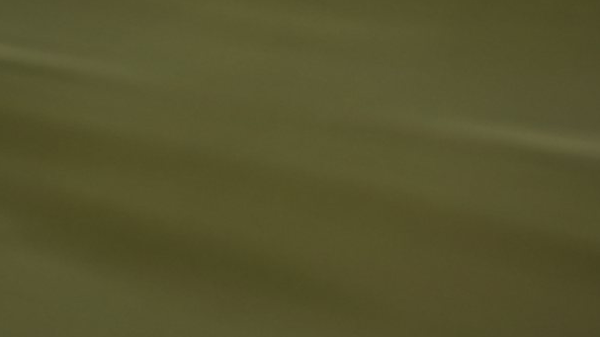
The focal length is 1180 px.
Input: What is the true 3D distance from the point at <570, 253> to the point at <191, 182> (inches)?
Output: The straight-line distance between the point at <570, 253> and the point at <191, 182> is 2.8 inches.
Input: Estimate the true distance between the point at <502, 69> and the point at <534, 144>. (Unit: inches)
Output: Taking depth into account, the point at <502, 69> and the point at <534, 144> are 0.7 inches apart.
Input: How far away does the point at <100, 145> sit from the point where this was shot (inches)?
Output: The photo places the point at <100, 145> at a depth of 9.2 inches.
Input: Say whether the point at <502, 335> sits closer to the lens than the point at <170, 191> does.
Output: yes
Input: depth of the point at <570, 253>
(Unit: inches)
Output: The camera depth at the point at <570, 253> is 7.8 inches.
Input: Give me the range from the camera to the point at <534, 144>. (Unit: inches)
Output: From the lens, the point at <534, 144> is about 8.3 inches away.
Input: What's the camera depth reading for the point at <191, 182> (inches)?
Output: The camera depth at the point at <191, 182> is 8.8 inches.
